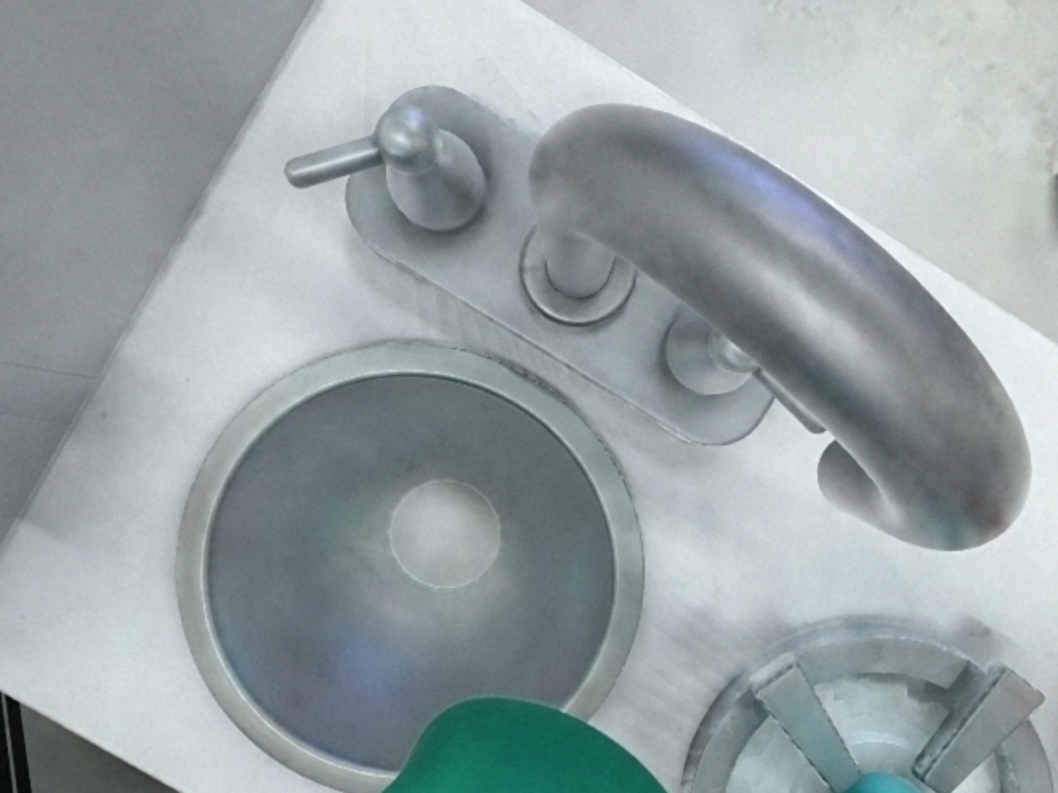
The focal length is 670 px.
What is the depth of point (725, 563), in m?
0.240
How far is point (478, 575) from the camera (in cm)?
30.0
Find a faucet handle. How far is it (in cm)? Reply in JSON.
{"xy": [424, 162], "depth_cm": 17.0}
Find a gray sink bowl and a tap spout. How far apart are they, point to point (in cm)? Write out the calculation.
Gray sink bowl: at (492, 577), depth ≈ 29.9 cm
Tap spout: at (845, 295), depth ≈ 7.1 cm
Gap across the image ≈ 11.1 cm
Depth gap = 29.9 − 7.1 = 22.8 cm
Total distance = √(gap across the image² + depth gap²) = √(11.1² + 22.8²) = 25.4 cm
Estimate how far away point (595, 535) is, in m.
0.259
